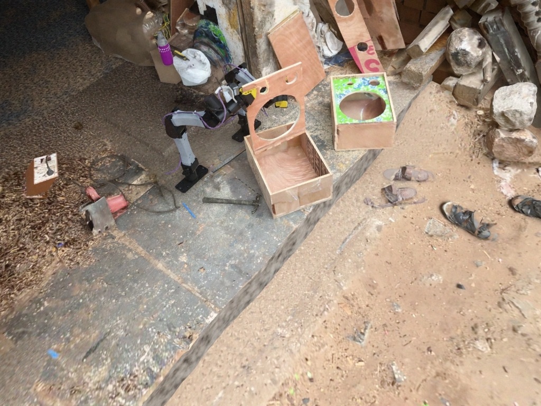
farthest of the plywood panel at (273, 89) and the floral speaker box at (361, 128)	The floral speaker box
real distance the point at (331, 82) to the red power saw at (103, 218)	1.45 m
depth margin the white crumpled bag at (200, 65) over the point at (270, 132)	0.48 m
depth at the red power saw at (103, 218)	2.29 m
the orange-brown electrical box at (42, 180) camera distance	2.31 m
closer to viewer the point at (218, 202) vs the point at (190, 77)	The point at (218, 202)
